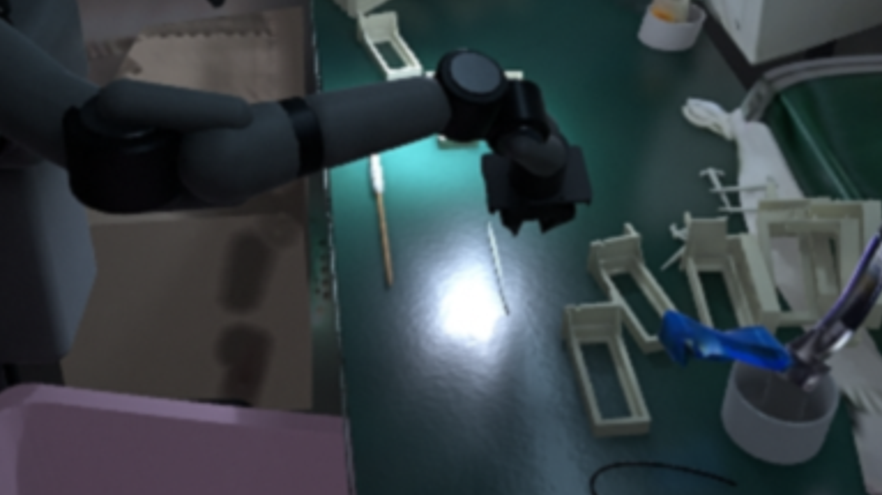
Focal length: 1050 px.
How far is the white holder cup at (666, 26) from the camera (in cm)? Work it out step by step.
Actual span: about 9.1 cm
Endpoints: (640, 26), (701, 26)
Span in pixels = 701 - 640 = 61 px
Distance from the camera = focal length * actual span / span in pixels = 1050 * 9.1 / 61 = 156.6 cm
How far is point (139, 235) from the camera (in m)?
1.651
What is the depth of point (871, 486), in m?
0.907
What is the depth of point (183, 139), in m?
0.779
